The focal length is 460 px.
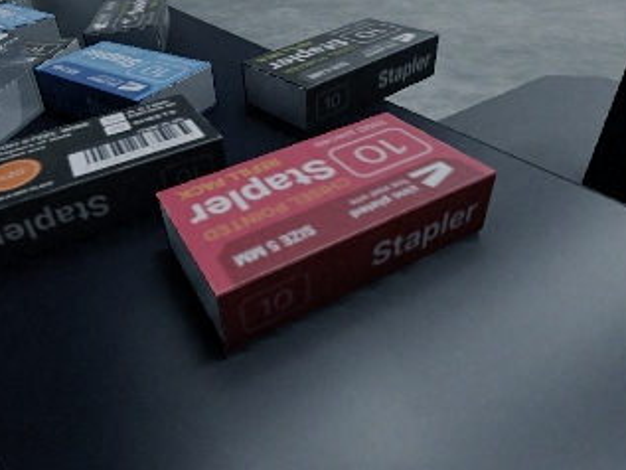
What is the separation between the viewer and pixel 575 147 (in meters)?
0.694

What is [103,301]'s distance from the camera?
0.077 meters

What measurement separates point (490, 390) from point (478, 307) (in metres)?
0.014

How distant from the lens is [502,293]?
7.9 cm

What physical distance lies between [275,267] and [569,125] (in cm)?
79.4

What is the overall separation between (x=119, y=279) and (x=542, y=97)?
870mm

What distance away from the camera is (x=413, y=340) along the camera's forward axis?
0.072 metres

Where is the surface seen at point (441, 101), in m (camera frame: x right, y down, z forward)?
(0.350, -0.392, 1.352)

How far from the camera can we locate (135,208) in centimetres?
9.0

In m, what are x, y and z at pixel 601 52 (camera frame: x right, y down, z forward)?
(0.899, -0.600, 1.578)

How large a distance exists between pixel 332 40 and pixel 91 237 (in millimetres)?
89

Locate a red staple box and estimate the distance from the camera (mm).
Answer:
(305, 216), 72 mm

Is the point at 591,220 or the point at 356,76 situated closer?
the point at 591,220

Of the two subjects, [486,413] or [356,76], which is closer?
[486,413]

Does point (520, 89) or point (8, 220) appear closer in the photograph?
point (8, 220)

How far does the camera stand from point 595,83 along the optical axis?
33.22 inches

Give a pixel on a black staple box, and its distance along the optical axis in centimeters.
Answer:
(295, 81), 11.1 centimeters

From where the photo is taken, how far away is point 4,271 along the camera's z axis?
0.082m

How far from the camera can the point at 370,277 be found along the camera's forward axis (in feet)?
0.255
